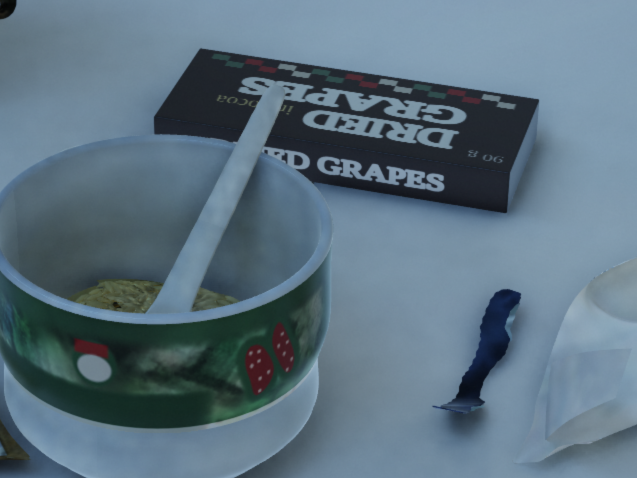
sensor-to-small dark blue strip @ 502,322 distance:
937 mm.
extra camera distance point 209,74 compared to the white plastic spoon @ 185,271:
210 mm.
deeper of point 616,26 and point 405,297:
Point 616,26.
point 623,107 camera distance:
1095 mm.
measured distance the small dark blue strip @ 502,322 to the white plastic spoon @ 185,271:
142 mm.
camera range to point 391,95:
1057 mm.
